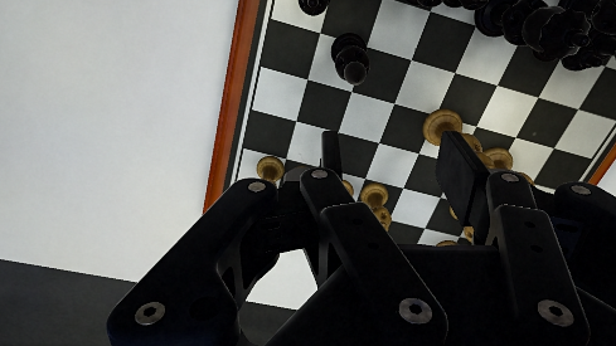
Q1. what depth is the point at 282,334 at
a) 30.4 centimeters
b) 7.4 centimeters
c) 15.0 centimeters
A1. b

Q2. Tell me the distance from the viewpoint to the point at 295,201.
a) 16.7 centimeters
b) 11.8 centimeters
c) 8.3 centimeters
d) 5.9 centimeters
A2. b

Q3. the camera and the point at 551,67 more than 52 centimeters apart?
a) Yes
b) No
A3. b

Q4. I'd like to know the distance between the point at 17,6 and the point at 295,201.
a) 34.8 centimeters
b) 67.7 centimeters
c) 131.6 centimeters
d) 255.9 centimeters
A4. a

Q5. Of the point at 478,326 and the point at 17,6, is the latter farther from the camera?
a) Yes
b) No
A5. a

Q6. what is distance of the point at 184,252 to the camera
a) 4.8 centimeters
b) 9.0 centimeters
c) 2.6 centimeters
d) 16.8 centimeters
A6. b

Q7. Does the point at 169,331 lie beyond 5 centimeters of the camera?
a) Yes
b) No
A7. a

Q8. What distance is there between the point at 478,326 and the point at 169,331?
a) 9.3 centimeters
b) 5.7 centimeters
A8. b

